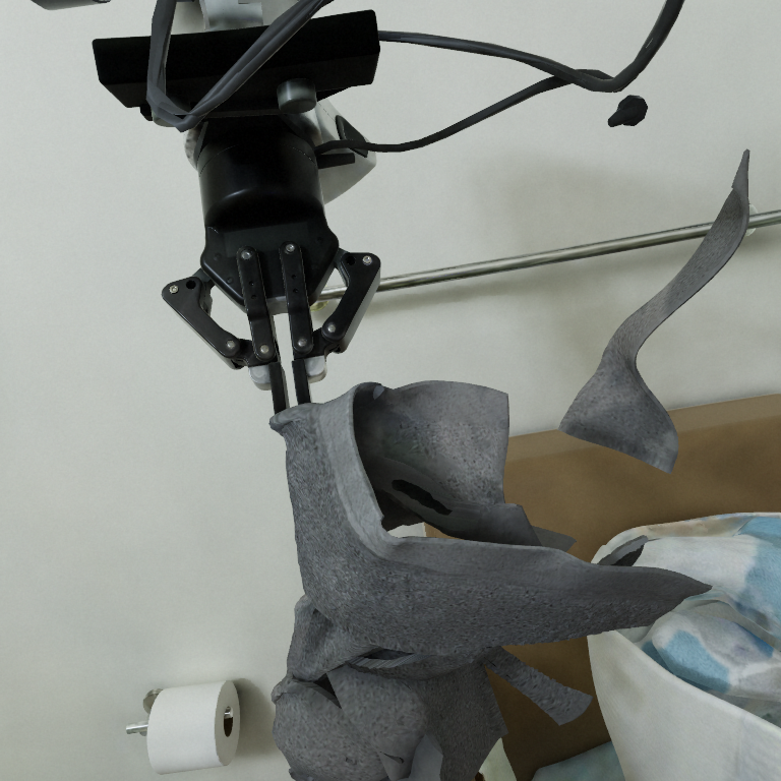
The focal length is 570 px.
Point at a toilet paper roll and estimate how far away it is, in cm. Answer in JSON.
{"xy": [199, 719], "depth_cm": 85.9}
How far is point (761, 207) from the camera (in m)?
0.805
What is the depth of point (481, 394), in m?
0.332
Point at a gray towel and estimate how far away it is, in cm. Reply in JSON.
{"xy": [354, 473], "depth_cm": 26.4}
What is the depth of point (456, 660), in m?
0.318
